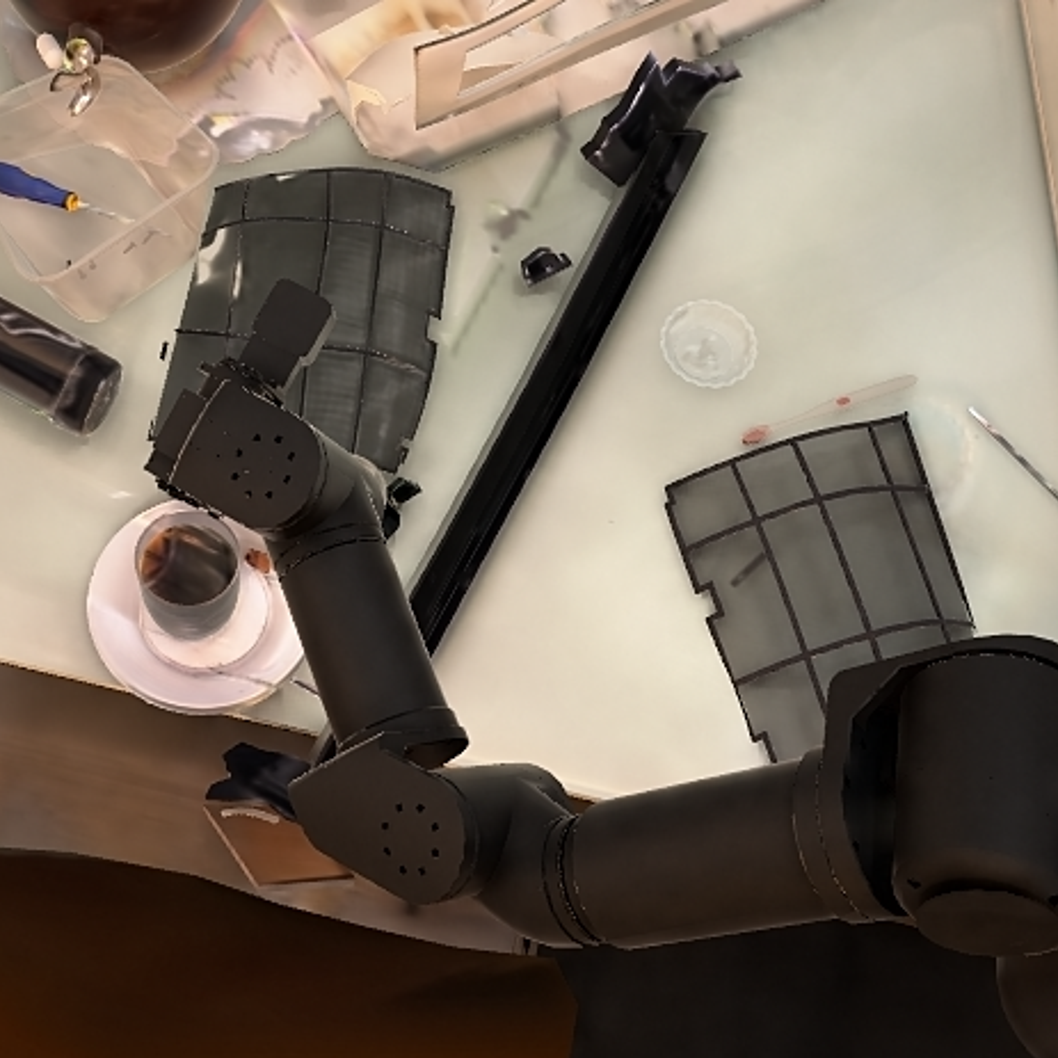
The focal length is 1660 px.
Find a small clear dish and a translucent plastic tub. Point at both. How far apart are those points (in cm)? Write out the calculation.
Small clear dish: at (693, 327), depth ≈ 147.5 cm
Translucent plastic tub: at (49, 135), depth ≈ 148.3 cm
Offset in the image plane ≈ 59.9 cm
Depth offset = 148.3 - 147.5 = 0.8 cm
Distance = √(offset in the image plane² + depth offset²) = √(59.9² + 0.8²) = 59.9 cm
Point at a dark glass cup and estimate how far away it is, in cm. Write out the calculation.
Location: (193, 581)
Edge pixels: (188, 510), (188, 639)
Apparent size = 639 - 510 = 129 px
Real size ≈ 10.6 cm
Distance = focal length × real size / apparent size = 1660 × 10.6 / 129 = 136.4 cm
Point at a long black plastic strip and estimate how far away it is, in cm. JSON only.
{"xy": [631, 142], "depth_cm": 147.5}
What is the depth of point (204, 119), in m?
1.516
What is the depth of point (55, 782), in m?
2.100
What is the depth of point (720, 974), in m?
1.777
